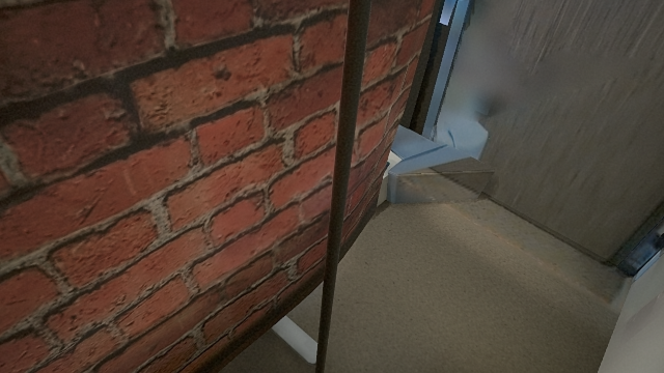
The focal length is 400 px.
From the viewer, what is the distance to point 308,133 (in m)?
0.575

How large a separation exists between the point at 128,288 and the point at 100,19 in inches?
11.67

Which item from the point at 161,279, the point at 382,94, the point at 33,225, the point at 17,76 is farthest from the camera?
the point at 382,94

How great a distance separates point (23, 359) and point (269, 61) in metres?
0.394

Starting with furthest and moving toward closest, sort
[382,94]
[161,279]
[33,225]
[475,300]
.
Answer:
[475,300] → [382,94] → [161,279] → [33,225]

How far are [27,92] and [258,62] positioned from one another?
21.4 cm

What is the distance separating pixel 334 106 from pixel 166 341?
0.415 metres

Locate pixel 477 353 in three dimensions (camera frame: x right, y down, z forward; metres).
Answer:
(0.533, 0.613, 1.464)

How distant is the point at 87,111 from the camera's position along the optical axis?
1.073 ft

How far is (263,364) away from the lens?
1386 millimetres

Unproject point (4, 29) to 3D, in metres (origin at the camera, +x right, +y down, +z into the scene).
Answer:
(-0.213, -0.102, 0.260)

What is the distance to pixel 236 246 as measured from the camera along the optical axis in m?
0.579

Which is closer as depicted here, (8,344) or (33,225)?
(33,225)

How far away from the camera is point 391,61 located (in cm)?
65.9

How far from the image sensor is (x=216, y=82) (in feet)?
1.335

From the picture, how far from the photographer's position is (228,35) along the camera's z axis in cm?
39.1

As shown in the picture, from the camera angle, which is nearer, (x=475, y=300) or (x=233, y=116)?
(x=233, y=116)

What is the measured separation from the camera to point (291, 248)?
690 mm

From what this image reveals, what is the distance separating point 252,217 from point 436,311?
1223 millimetres

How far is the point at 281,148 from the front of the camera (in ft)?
1.780

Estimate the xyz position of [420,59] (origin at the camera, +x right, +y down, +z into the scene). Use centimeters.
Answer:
(42.1, -60.4, 190.2)

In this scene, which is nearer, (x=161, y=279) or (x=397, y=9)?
(x=161, y=279)

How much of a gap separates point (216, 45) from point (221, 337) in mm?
489
